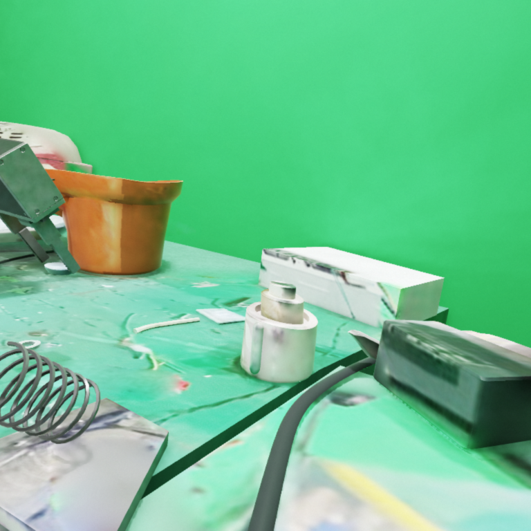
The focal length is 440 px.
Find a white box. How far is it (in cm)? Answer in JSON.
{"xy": [334, 275], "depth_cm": 61.7}
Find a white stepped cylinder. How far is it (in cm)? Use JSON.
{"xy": [276, 351], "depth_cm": 38.4}
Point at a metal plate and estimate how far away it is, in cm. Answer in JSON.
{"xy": [110, 467], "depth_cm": 24.3}
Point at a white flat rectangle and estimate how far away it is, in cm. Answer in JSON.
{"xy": [225, 314], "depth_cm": 53.6}
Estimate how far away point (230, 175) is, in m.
0.877
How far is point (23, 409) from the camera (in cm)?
30.0
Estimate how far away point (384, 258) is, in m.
0.776
